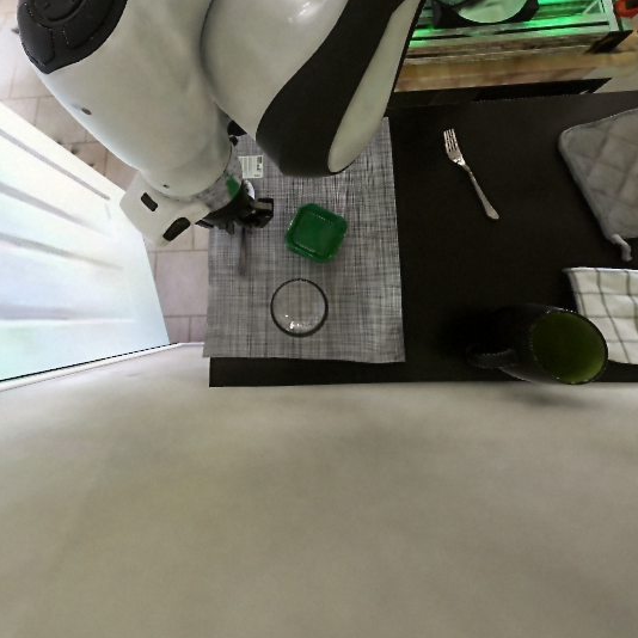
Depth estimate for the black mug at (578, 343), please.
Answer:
Depth: 418 millimeters.
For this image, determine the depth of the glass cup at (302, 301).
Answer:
Close to 454 millimeters.
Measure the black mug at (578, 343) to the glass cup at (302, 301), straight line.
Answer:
Estimated: 374 millimeters.
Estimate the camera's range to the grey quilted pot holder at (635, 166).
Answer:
Roughly 486 millimeters.
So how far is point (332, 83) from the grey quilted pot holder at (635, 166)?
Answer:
Just about 655 millimeters.
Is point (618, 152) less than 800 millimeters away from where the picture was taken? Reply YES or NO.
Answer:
YES.
